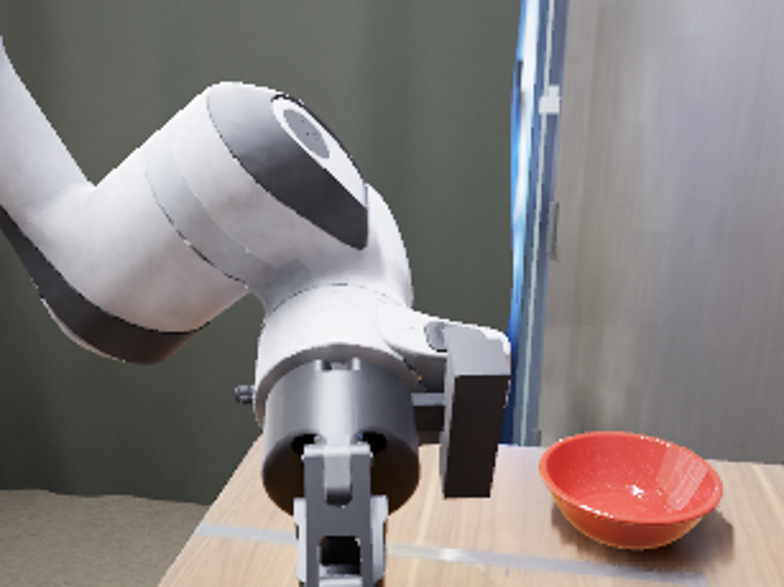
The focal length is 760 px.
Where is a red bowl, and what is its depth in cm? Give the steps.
Position in the image: (672, 488)
Opposite edges: (549, 490), (722, 490)
Apparent span = 722 - 549 = 173 px
True span ~ 15.6 cm
Depth = focal length * true span / apparent span = 760 * 15.6 / 173 = 68.5 cm
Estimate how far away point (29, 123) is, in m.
0.41
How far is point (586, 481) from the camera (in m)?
0.79
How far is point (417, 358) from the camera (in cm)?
37.0
